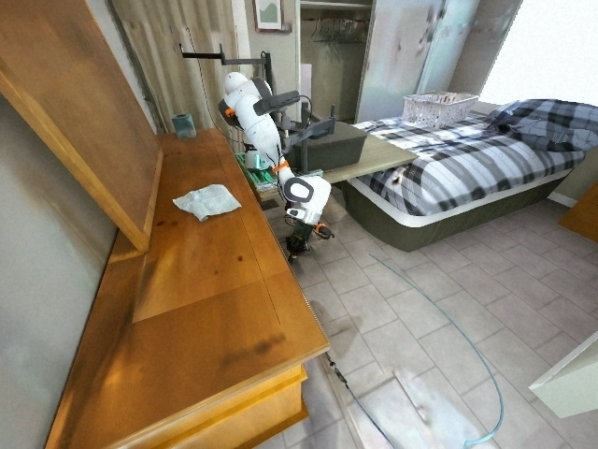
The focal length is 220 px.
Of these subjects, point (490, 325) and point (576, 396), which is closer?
point (576, 396)

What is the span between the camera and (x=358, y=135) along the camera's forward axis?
1325mm

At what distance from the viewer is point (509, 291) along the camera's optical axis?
154.8cm

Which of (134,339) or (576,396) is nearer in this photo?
(134,339)

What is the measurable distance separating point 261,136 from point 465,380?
5.118 ft

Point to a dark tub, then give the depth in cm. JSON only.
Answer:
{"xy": [323, 157], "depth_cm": 128.9}

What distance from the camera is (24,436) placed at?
0.331 m

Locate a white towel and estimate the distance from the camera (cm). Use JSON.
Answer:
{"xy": [220, 200], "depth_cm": 88.7}

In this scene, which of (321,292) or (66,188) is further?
(321,292)

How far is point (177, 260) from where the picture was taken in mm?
651

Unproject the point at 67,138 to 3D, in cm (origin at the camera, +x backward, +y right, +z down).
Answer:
(-48.9, -52.1, -19.3)

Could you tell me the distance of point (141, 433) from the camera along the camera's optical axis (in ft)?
1.188

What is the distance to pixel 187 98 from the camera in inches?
73.89

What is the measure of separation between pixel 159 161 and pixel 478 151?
85.10 inches

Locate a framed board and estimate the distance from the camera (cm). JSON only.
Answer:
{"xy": [94, 96], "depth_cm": 68.8}

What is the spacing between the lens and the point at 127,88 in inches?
41.33

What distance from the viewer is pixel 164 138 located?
1.509 metres

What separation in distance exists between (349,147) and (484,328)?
139.8 cm

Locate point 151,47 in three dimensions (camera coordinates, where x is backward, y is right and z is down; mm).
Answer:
(-1616, -1096, -1318)

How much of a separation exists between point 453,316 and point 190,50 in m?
2.728

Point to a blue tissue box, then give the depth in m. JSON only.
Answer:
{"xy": [183, 130], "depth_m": 1.483}
